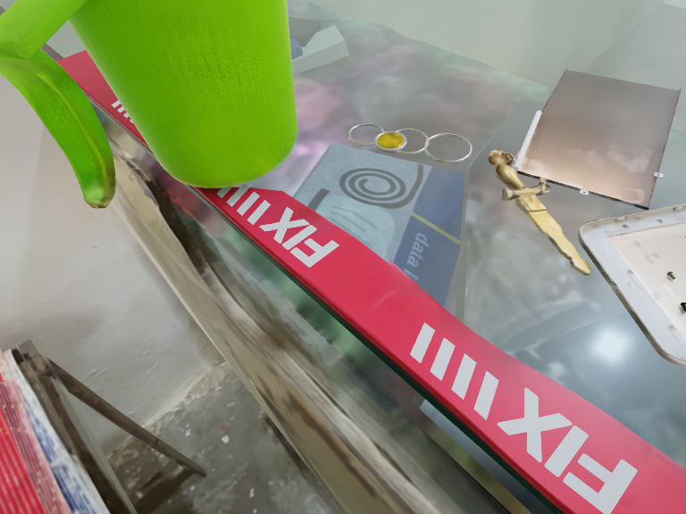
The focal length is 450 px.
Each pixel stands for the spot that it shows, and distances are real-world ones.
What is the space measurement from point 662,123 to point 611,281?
147 mm

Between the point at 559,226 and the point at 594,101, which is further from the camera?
the point at 594,101

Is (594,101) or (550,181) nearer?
(550,181)

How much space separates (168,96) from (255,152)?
56 millimetres

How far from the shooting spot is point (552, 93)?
310 millimetres

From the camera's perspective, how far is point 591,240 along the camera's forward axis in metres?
0.224

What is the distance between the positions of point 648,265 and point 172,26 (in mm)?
238

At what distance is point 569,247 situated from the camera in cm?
22.0

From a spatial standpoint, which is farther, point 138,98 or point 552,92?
point 552,92

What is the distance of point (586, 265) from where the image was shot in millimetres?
213

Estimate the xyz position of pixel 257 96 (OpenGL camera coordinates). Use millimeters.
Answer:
(-44, 83, -235)

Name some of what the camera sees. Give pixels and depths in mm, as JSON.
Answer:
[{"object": "flat reflective panel", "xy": [561, 143], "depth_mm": 276}, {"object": "green plastic mug", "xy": [184, 64], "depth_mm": 204}, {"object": "silver linked rings", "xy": [386, 139], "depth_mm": 289}]

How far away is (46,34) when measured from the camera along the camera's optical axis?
0.164m

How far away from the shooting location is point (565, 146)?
27.4cm

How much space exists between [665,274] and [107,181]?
0.267 meters

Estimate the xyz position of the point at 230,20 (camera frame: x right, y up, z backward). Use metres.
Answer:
(-0.050, 0.104, -0.198)

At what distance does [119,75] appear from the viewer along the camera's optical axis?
214 millimetres

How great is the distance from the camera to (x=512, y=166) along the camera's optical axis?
0.266m
